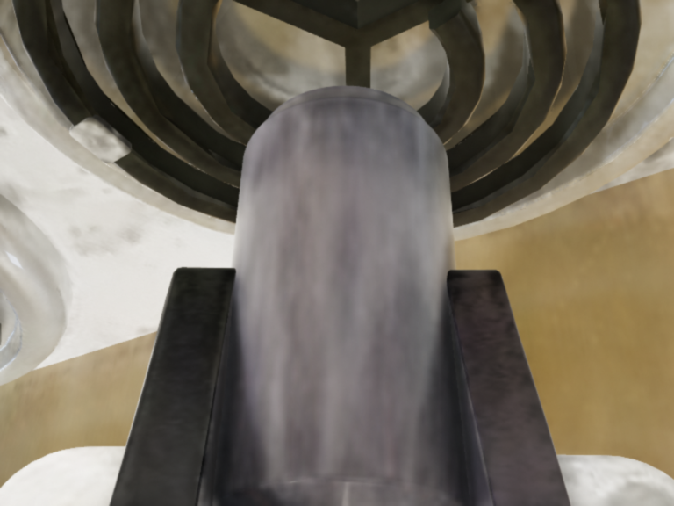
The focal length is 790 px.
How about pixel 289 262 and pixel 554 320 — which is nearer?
pixel 289 262

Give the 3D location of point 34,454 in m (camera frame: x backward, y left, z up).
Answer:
(-0.239, 0.091, -0.061)

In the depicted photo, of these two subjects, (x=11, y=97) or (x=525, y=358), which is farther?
(x=11, y=97)

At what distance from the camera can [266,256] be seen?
8.7 cm

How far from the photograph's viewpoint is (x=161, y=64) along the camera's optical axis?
13.8cm

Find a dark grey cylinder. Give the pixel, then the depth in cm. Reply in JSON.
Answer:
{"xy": [353, 298], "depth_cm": 8.1}

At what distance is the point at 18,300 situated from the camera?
0.641 feet

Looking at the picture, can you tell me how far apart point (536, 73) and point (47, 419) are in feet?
0.614

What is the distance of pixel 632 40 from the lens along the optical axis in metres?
0.119

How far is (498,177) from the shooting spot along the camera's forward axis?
0.498 feet

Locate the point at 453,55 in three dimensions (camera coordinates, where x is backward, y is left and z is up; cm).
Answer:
(-12.1, -1.8, 3.0)

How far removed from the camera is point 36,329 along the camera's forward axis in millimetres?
209

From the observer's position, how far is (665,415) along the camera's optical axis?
0.488 ft

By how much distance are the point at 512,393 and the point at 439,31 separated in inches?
2.46

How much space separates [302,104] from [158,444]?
4.6cm

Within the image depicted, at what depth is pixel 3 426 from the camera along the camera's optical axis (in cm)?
25.4

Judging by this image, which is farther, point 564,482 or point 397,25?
point 397,25

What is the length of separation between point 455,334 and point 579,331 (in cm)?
9.2
